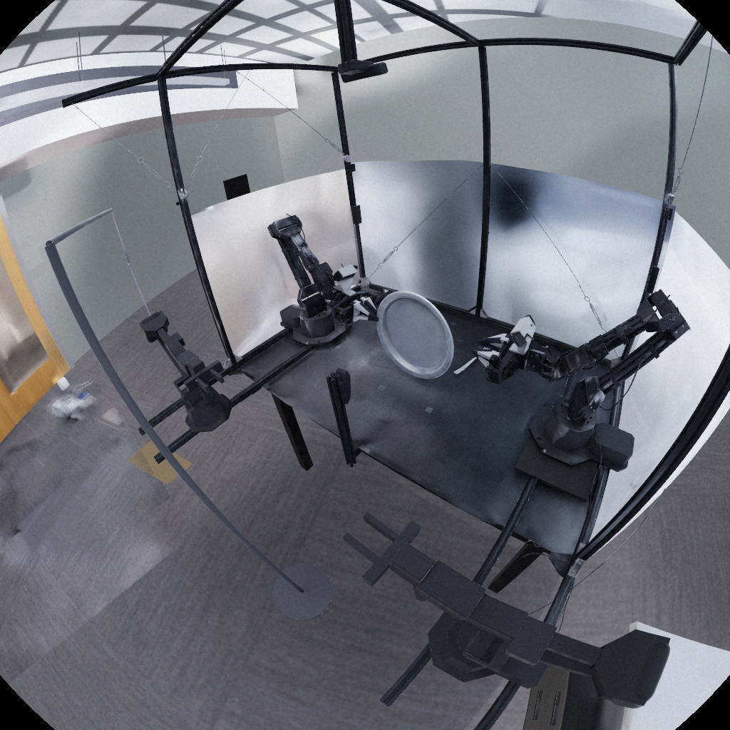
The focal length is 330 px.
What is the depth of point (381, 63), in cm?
38.2
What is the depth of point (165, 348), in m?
0.89
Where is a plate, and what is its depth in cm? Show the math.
Location: (402, 338)
Edges: (393, 292), (436, 377)
Size in pixels = sqrt((436 - 393)^2 + (377 - 292)^2) = 95 px
Real size ≈ 26.2 cm
Distance from the camera = focal length * real size / size in pixels = 330 * 26.2 / 95 = 91.0 cm
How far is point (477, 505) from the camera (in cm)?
66.8
